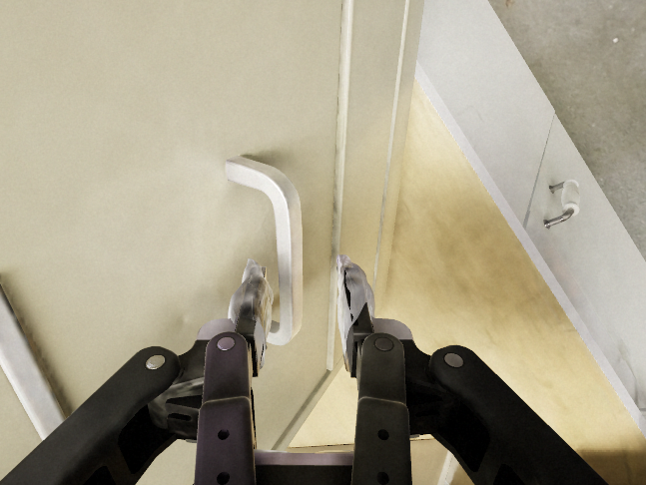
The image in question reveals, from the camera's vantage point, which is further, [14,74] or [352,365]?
[352,365]

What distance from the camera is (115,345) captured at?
132 mm

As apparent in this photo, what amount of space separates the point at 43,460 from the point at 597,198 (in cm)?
104.5

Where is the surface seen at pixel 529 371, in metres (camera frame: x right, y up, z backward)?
(0.202, -0.126, -0.388)

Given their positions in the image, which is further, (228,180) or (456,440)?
(228,180)

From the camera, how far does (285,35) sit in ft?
0.540

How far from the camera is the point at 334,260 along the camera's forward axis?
284mm

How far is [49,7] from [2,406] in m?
0.106

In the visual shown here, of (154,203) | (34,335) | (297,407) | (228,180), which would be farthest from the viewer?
(297,407)

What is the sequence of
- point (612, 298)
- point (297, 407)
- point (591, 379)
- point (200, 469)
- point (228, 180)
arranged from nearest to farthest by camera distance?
1. point (200, 469)
2. point (228, 180)
3. point (297, 407)
4. point (591, 379)
5. point (612, 298)

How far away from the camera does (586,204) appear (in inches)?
29.58

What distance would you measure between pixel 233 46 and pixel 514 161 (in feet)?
1.554

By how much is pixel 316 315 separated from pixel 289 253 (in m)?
0.136

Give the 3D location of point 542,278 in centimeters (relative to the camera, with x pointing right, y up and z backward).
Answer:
(18.9, -3.1, -34.1)

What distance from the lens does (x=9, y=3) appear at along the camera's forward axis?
0.080 m

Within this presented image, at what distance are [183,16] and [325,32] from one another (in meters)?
0.093

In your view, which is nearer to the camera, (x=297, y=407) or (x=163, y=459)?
(x=163, y=459)

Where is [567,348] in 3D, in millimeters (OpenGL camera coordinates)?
(220, -95, -358)

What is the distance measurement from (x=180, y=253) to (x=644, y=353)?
709 mm

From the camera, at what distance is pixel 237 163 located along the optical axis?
6.00 inches

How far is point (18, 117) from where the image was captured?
88 millimetres

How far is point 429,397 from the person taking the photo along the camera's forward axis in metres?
0.108

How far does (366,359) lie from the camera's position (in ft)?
0.352
